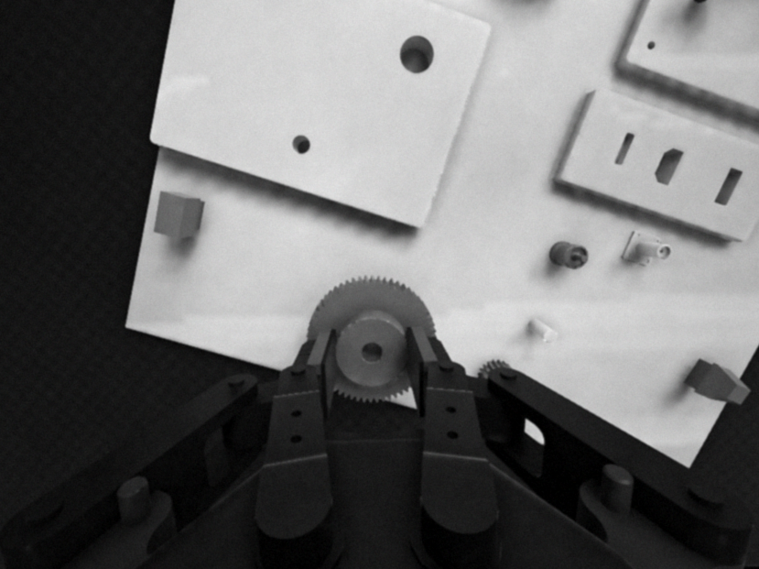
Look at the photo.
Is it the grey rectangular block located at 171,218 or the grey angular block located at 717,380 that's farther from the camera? It's the grey angular block.
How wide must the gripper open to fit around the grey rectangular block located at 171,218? roughly 1 in
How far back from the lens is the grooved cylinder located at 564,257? It's roughly 7 in from the lens.
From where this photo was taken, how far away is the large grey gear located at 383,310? About 6 in.
